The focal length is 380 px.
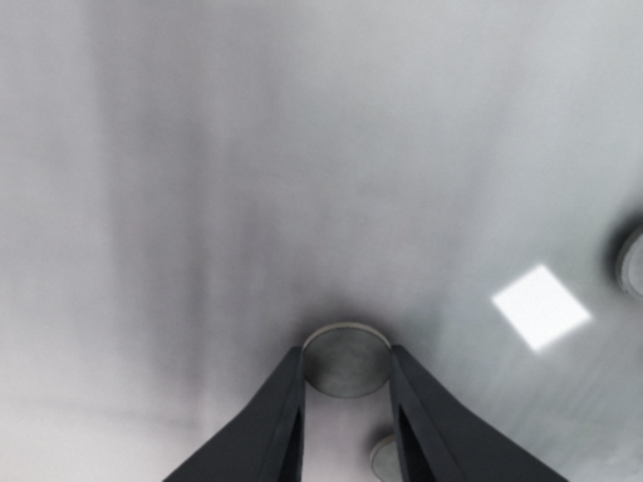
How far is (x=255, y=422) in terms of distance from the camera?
6.4cm

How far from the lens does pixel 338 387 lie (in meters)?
0.105

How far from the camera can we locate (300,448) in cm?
9.0

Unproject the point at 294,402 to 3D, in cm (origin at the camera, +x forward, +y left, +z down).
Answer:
(8.1, 0.6, 3.5)

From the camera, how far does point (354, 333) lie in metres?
0.096

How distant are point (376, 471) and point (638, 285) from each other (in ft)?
0.298

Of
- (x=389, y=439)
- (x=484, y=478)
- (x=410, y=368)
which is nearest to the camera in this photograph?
(x=484, y=478)

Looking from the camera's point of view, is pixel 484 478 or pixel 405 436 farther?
pixel 405 436

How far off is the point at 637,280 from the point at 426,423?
6.3 centimetres

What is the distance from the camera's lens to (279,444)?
65 mm

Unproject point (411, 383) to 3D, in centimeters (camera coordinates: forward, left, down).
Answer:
(7.7, -1.8, 2.9)

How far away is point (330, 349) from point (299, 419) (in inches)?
0.73

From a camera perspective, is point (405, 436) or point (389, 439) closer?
point (405, 436)

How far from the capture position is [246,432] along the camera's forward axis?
0.061 m

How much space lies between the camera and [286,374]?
8.2 cm

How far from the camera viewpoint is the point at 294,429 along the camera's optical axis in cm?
9.0
